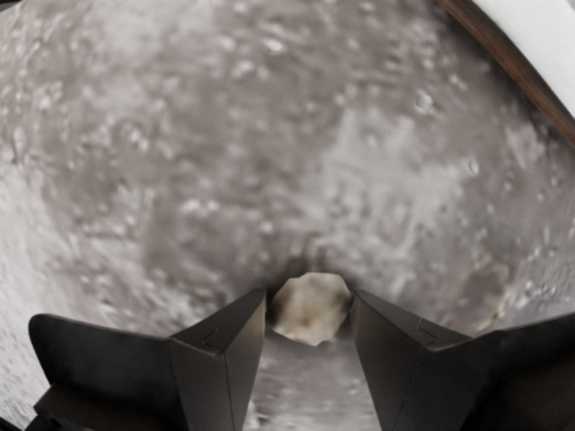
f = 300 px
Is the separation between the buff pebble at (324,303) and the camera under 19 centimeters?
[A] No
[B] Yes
B

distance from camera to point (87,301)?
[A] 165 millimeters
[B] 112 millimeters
B

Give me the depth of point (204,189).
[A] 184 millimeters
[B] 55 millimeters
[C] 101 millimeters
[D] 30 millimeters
C

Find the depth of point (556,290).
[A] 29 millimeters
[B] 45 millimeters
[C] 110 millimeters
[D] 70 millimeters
C

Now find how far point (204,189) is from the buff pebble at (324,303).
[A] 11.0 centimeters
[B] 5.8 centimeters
B

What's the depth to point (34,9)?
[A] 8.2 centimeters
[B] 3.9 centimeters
A

